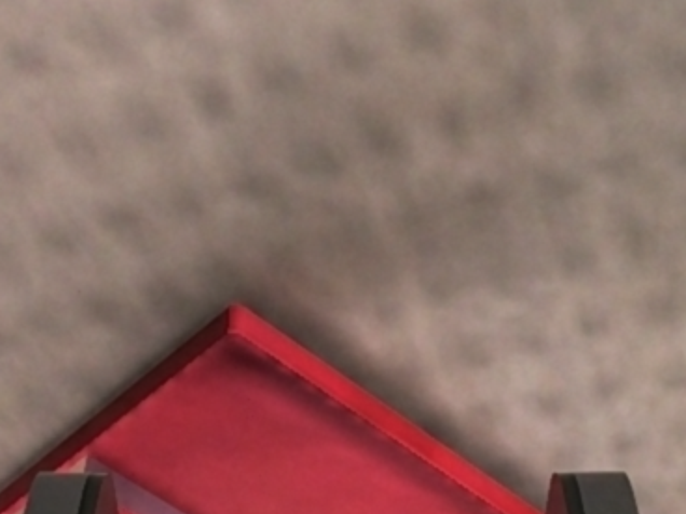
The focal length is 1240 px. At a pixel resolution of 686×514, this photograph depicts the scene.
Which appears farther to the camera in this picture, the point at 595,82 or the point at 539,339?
the point at 539,339

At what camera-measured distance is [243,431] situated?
0.513 ft

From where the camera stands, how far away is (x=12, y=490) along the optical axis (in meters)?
0.17

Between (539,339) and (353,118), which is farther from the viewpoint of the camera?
(539,339)

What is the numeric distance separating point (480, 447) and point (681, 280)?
0.124 feet

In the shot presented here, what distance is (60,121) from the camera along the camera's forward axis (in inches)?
5.36

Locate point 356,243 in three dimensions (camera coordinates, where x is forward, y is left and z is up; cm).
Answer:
(14.8, -0.2, 0.2)

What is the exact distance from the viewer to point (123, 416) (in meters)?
0.15

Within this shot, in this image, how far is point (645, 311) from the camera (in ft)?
0.51

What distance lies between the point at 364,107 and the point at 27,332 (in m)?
0.05

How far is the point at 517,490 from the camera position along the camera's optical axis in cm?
17.7

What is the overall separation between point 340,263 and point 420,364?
0.065 feet

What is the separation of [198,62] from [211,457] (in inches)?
2.13

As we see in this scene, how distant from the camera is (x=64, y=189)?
0.14 meters

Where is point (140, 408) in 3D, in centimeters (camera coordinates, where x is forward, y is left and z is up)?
(15.4, 2.5, -1.9)

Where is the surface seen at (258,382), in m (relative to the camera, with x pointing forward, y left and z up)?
(0.151, 0.010, -0.015)

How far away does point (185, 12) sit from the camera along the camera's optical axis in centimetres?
12.8

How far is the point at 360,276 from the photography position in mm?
151

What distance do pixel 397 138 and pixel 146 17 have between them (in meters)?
0.03
